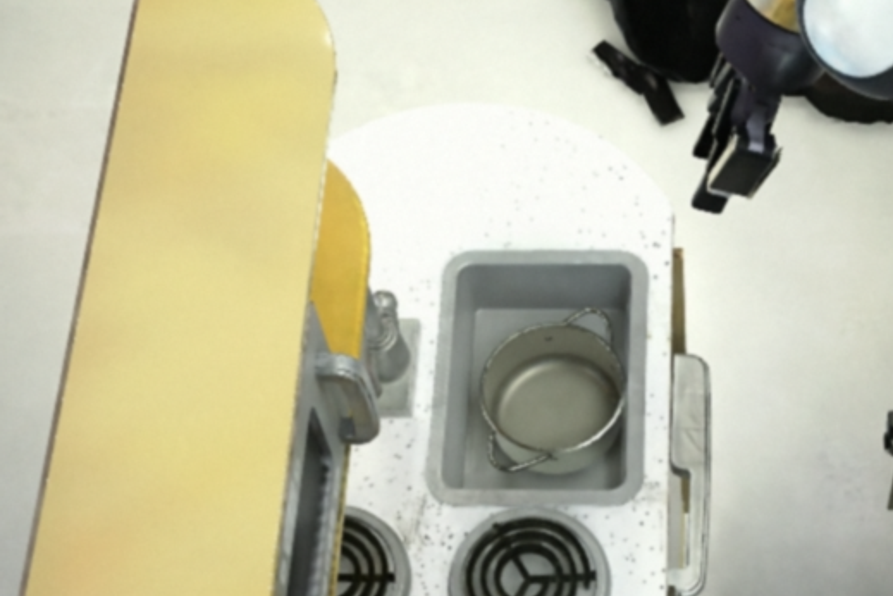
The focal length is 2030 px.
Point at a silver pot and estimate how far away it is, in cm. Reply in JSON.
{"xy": [546, 371], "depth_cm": 186.2}
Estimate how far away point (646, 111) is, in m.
2.619
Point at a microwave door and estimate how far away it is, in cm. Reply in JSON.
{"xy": [295, 572], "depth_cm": 135.8}
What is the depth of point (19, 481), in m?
2.413
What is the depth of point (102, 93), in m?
2.701
